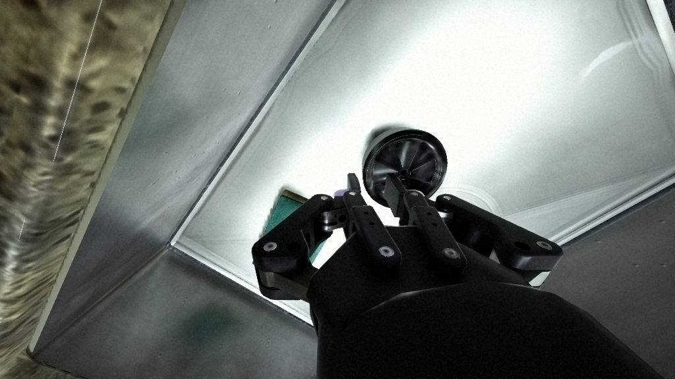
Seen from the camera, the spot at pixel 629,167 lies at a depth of 0.222 m.
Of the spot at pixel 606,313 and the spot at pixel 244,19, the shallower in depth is the spot at pixel 244,19.
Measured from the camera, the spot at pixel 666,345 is 0.170 m away.
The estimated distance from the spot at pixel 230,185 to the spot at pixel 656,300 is 0.442 m.
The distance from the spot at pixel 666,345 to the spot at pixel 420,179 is 0.243 m.
